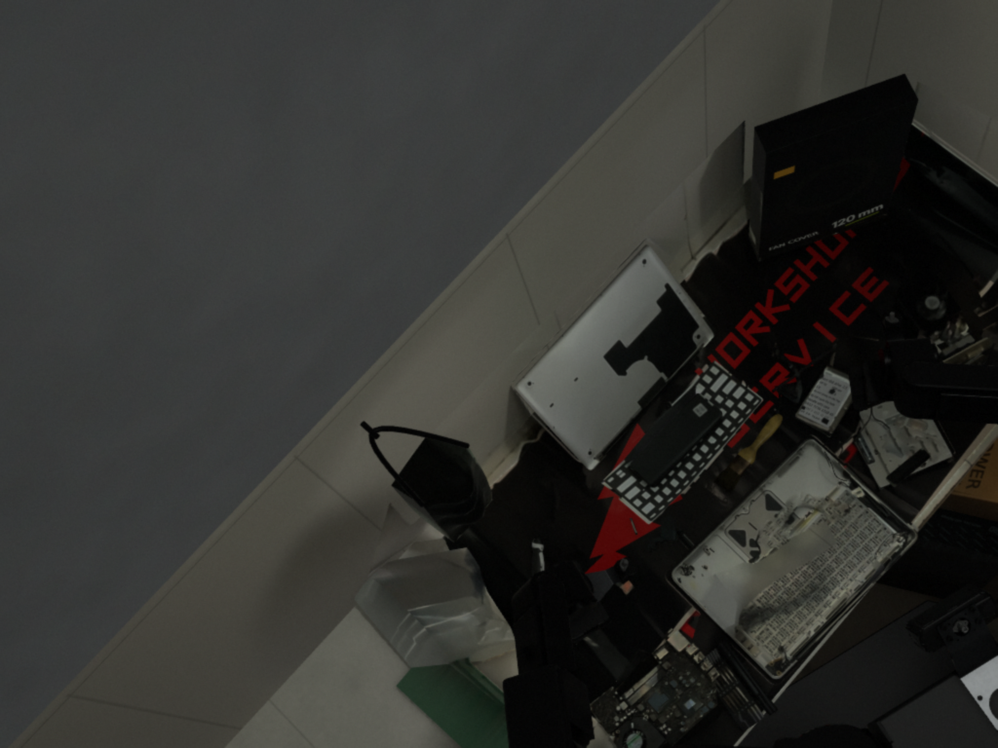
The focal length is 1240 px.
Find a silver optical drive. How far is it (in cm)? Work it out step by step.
Position in the image: (900, 442)
Opposite edges: (860, 455), (933, 421)
Size in pixels = sqrt((933 - 860)^2 + (455 - 421)^2) = 81 px
Physical size: about 13.2 cm
Depth = focal length * physical size / size in pixels = 1240 * 13.2 / 81 = 202.1 cm
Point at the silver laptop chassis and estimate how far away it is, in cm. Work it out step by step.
Position in the image: (764, 596)
Opposite edges: (722, 629), (865, 486)
Size in pixels = sqrt((865 - 722)^2 + (629 - 486)^2) = 202 px
Physical size: about 33.2 cm
Depth = focal length * physical size / size in pixels = 1240 * 33.2 / 202 = 203.8 cm
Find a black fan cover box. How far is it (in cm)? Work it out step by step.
Position in the image: (845, 159)
Opposite edges: (750, 196), (907, 141)
Size in pixels = sqrt((907 - 750)^2 + (196 - 141)^2) = 166 px
Physical size: about 25.6 cm
Depth = focal length * physical size / size in pixels = 1240 * 25.6 / 166 = 191.2 cm
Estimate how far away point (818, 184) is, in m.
1.995
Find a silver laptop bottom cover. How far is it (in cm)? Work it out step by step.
Position in the image: (577, 405)
Opposite edges: (551, 430), (683, 288)
Size in pixels = sqrt((683 - 551)^2 + (430 - 288)^2) = 194 px
Physical size: about 33.3 cm
Depth = focal length * physical size / size in pixels = 1240 * 33.3 / 194 = 212.8 cm
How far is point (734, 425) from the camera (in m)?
2.113
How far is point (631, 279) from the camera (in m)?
2.081
